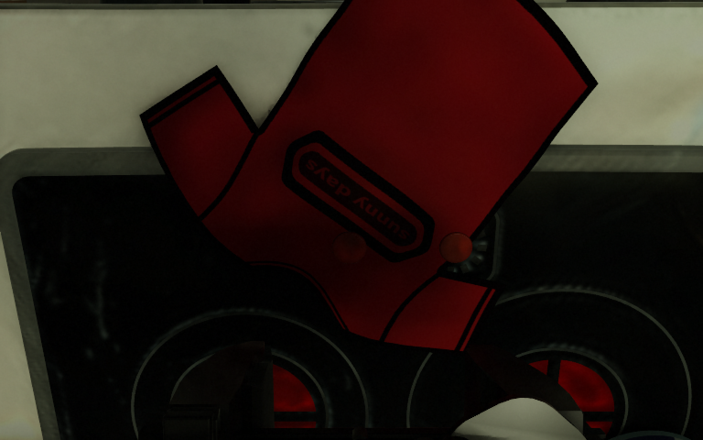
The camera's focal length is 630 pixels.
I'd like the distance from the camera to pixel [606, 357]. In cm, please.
The camera is 23.2 cm from pixel [606, 357].

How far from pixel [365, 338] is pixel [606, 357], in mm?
The distance is about 90 mm.

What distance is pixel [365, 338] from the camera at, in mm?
About 228 mm from the camera.

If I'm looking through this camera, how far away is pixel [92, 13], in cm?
Approximately 19.5 cm.

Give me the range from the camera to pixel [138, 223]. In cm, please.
About 21.4 cm.

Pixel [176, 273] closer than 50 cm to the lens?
yep

